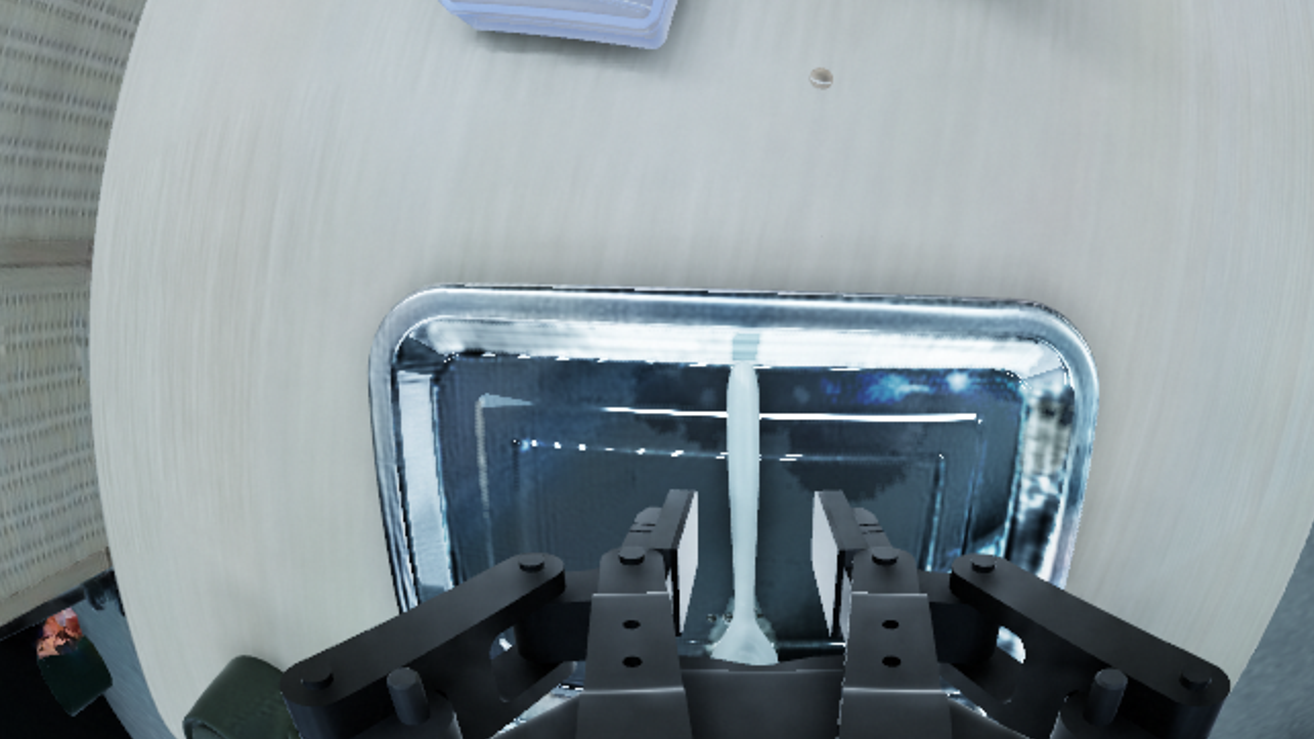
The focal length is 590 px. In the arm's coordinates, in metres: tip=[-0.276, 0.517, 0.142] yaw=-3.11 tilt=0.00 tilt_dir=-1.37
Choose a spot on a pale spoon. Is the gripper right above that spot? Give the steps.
Pale spoon: at (739, 408)
Spot straight below the gripper: (754, 471)
Offset right in the picture ≈ -0.005 m
Offset up in the picture ≈ 0.021 m
Picture right, in the arm's axes = (cos(yaw), sin(yaw)) = (cos(-3.11), sin(-3.11)) = (-1.000, -0.032)
Picture up, in the arm's axes = (-sin(yaw), cos(yaw)) = (0.032, -1.000)
Move = offset right * picture right + offset up * picture up = -0.005 * (-1.000, -0.032) + 0.021 * (0.032, -1.000) = (0.006, -0.021) m
Goal = tip + move = (-0.276, 0.517) + (0.006, -0.021) = (-0.270, 0.496) m
Length of the move = sqrt(0.006^2 + (-0.021)^2) = 0.022 m
Lined up (within 0.02 m)? 0.022 >= 0.02, so no
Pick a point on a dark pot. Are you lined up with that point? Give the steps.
Dark pot: at (246, 713)
Spot straight below the gripper: (754, 471)
Offset right in the picture ≈ -0.254 m
Offset up in the picture ≈ -0.151 m
Picture right, in the arm's axes = (cos(yaw), sin(yaw)) = (cos(-3.11), sin(-3.11)) = (-1.000, -0.032)
Picture up, in the arm's axes = (-sin(yaw), cos(yaw)) = (0.032, -1.000)
Move = offset right * picture right + offset up * picture up = -0.254 * (-1.000, -0.032) + (-0.151) * (0.032, -1.000) = (0.249, 0.159) m
Goal = tip + move = (-0.276, 0.517) + (0.249, 0.159) = (-0.027, 0.676) m
Length of the move = sqrt(0.249^2 + 0.159^2) = 0.295 m
Lined up (within 0.02 m)? 0.295 >= 0.02, so no
